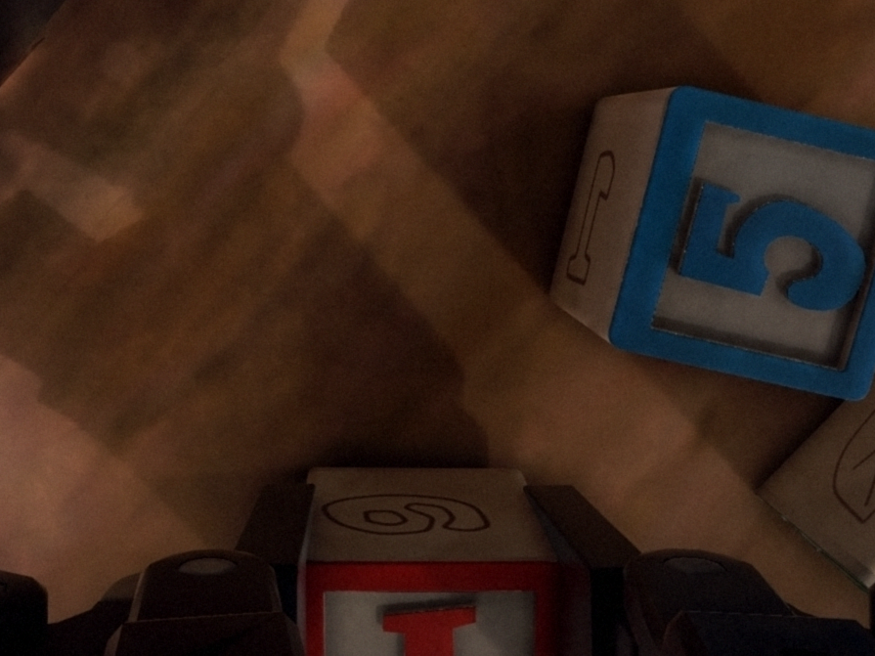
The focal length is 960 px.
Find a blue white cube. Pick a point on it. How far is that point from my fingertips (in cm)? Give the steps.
Where the fingertips would meet: pixel (416, 563), depth ≈ 12.8 cm
Blue white cube: pixel (735, 209), depth ≈ 10.5 cm
Ahead = object depth − fingertip depth = 10.5 − 12.8 = -2.3 cm
Right of the fingertips ≈ 3.3 cm
Down from the fingertips ≈ -4.6 cm
Total distance = √(ahead² + right² + down²) = √((-2.3)² + 3.3² + (-4.6)²) = 6.1 cm
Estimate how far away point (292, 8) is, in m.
0.120
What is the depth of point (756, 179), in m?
0.104
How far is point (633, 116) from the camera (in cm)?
11.3
